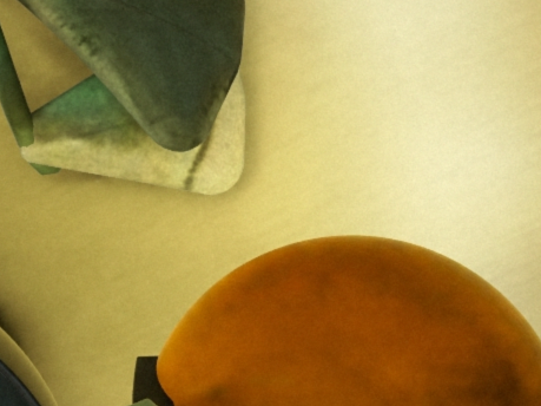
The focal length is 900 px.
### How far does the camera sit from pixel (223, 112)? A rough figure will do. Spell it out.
thirty centimetres

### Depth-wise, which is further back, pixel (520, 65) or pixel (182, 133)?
pixel (520, 65)

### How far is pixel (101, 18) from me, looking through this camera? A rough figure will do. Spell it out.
twenty-five centimetres

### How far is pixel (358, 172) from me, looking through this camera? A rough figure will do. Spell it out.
thirty-two centimetres

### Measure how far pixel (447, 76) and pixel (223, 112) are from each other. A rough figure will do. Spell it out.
eight centimetres

